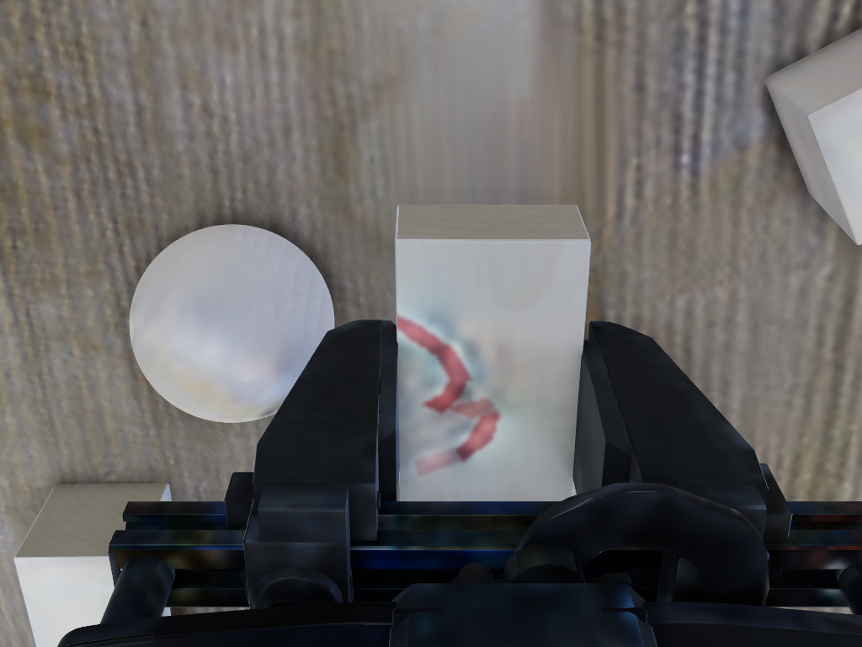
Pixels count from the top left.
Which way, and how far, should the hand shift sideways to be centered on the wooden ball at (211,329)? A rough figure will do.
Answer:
left by 0.05 m
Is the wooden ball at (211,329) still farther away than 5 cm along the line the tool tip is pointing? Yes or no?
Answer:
no
